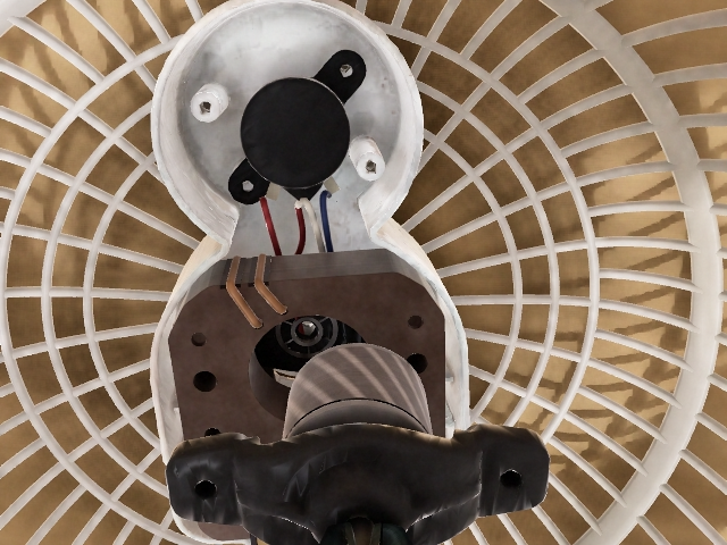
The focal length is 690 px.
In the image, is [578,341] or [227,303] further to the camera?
[578,341]

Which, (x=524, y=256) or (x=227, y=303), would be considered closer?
(x=227, y=303)

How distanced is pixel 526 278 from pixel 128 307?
106mm

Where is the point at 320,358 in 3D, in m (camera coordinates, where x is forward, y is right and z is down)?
(0.118, -0.007, 0.015)

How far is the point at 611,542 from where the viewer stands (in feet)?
0.576

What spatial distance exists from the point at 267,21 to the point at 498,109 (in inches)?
2.30

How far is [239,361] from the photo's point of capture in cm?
14.7

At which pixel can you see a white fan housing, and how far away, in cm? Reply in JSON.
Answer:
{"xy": [241, 34], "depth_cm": 15.2}

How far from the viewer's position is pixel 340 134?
147 millimetres

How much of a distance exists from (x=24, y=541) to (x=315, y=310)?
0.136 meters

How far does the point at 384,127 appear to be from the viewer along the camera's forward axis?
16.3cm

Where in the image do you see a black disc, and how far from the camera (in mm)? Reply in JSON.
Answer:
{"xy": [286, 122], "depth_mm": 145}

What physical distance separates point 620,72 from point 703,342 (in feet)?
0.215

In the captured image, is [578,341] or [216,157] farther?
[578,341]

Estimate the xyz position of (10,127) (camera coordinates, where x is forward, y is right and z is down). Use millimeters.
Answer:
(168, -86, -35)

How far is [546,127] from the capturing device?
0.521 ft

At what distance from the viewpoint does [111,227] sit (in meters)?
0.177

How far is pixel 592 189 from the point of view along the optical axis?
0.176 metres

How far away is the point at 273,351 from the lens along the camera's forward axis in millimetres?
173
